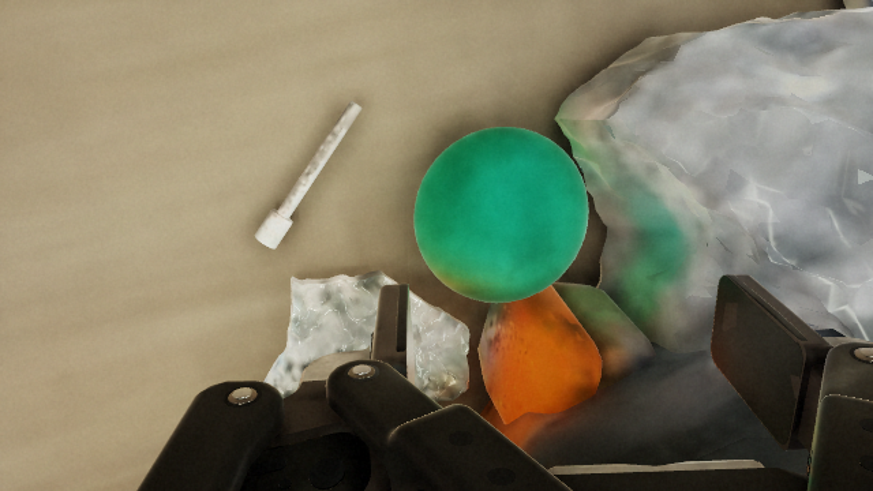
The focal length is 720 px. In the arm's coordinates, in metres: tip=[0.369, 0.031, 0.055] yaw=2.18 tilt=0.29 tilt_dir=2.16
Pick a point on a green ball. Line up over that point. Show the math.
Green ball: pixel (479, 229)
Going straight down, the gripper lands at: (478, 233)
Offset right in the image ≈ 0.001 m
Offset up in the image ≈ 0.001 m
Image right, in the arm's axes = (cos(yaw), sin(yaw)) = (cos(2.18), sin(2.18)) = (-0.572, 0.820)
Image up, in the arm's axes = (-sin(yaw), cos(yaw)) = (-0.820, -0.572)
Move = offset right * image right + offset up * image up = 0.001 * (-0.572, 0.820) + 0.001 * (-0.820, -0.572) = (-0.001, 0.000) m
Target = tip + move = (0.369, 0.031) + (-0.001, 0.000) = (0.368, 0.031) m
Distance to move = sqrt((-0.001)^2 + 0.000^2) = 0.001 m
Lined up before the move (within 0.02 m)? 0.001 < 0.02, so yes
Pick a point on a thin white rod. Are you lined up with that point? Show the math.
Thin white rod: pixel (281, 218)
Going straight down, the gripper lands at: (478, 233)
Offset right in the image ≈ -0.055 m
Offset up in the image ≈ 0.001 m
Image right, in the arm's axes = (cos(yaw), sin(yaw)) = (cos(2.18), sin(2.18)) = (-0.572, 0.820)
Image up, in the arm's axes = (-sin(yaw), cos(yaw)) = (-0.820, -0.572)
Move = offset right * image right + offset up * image up = -0.055 * (-0.572, 0.820) + 0.001 * (-0.820, -0.572) = (0.031, -0.046) m
Target = tip + move = (0.369, 0.031) + (0.031, -0.046) = (0.400, -0.015) m
Distance to move = sqrt(0.031^2 + (-0.046)^2) = 0.055 m
Lined up (within 0.02 m)? 0.055 >= 0.02, so no
